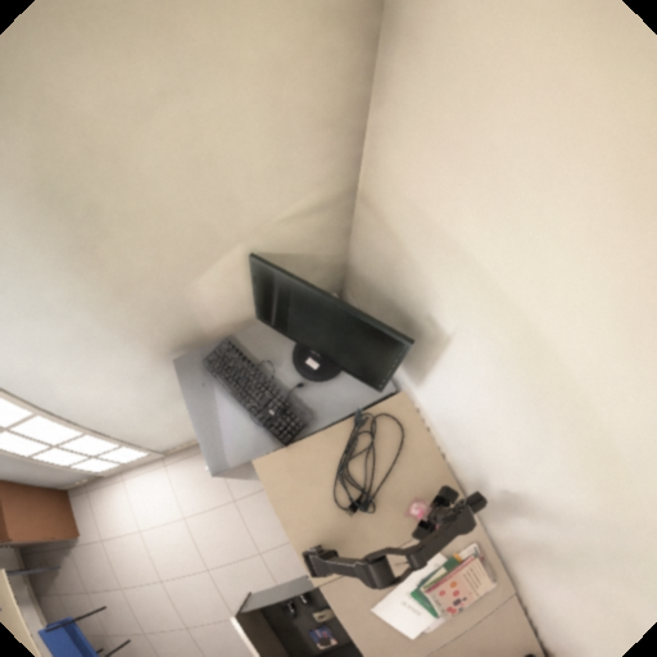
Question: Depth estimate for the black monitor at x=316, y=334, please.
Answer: 0.938 meters.

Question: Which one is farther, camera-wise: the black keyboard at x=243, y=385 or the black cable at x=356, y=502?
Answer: The black keyboard.

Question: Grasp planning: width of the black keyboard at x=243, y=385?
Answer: 0.140 meters.

